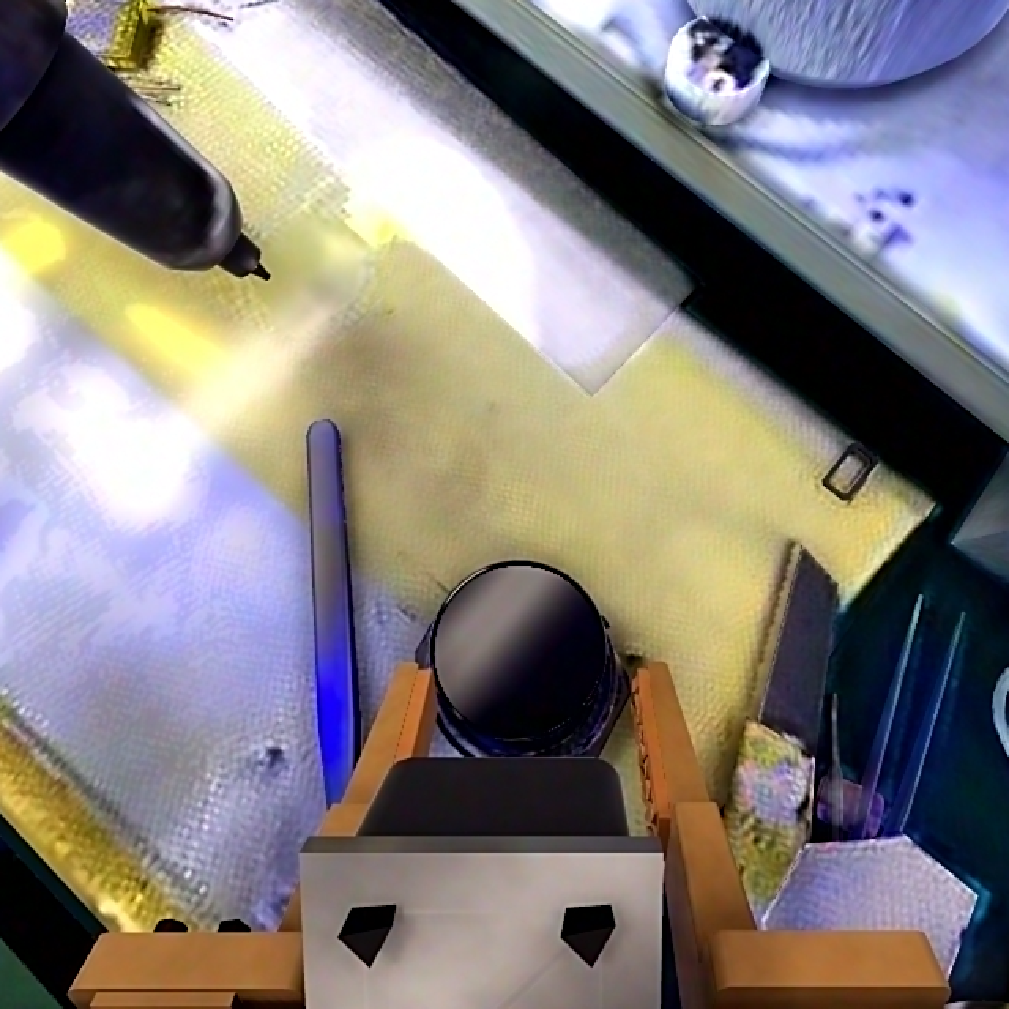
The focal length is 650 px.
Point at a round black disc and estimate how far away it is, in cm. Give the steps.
Pixel: (498, 634)
Edge pixels: (517, 560), (517, 740)
Apparent size = 740 - 560 = 180 px
True size ≈ 4.4 cm
Distance = focal length * true size / apparent size = 650 * 4.4 / 180 = 15.9 cm
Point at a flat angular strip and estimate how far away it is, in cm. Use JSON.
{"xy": [781, 792], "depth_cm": 16.5}
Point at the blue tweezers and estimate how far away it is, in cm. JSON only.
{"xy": [333, 565], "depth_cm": 17.7}
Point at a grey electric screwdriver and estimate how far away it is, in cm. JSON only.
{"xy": [185, 215], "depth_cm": 13.9}
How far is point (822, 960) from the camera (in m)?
0.077
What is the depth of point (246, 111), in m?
0.213
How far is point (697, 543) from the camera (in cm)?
18.5
